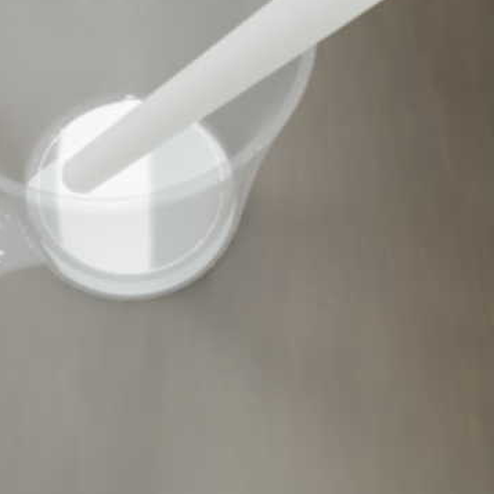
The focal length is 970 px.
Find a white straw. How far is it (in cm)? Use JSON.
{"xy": [299, 4], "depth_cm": 17.3}
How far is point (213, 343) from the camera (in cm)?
27.5
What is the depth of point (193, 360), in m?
0.273
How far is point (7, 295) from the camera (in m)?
0.273
